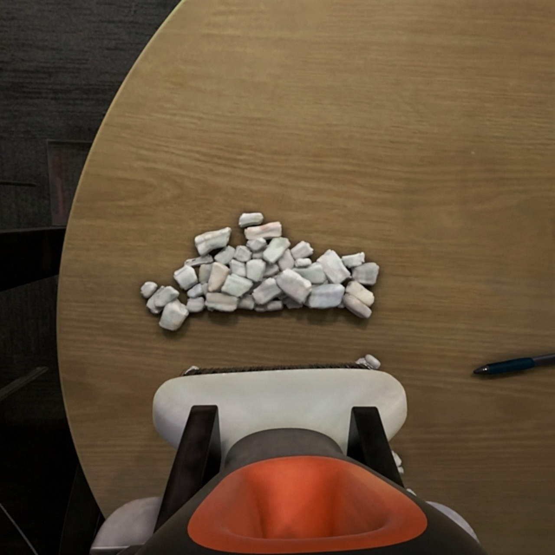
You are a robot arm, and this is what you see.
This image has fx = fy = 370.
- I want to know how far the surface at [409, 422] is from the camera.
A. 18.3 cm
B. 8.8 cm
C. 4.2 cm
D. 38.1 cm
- D
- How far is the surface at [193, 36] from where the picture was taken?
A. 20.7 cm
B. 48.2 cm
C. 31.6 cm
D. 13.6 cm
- C
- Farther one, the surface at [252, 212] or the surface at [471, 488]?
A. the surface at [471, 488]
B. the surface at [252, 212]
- A
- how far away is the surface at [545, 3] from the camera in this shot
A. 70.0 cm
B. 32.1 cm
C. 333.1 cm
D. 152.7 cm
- B
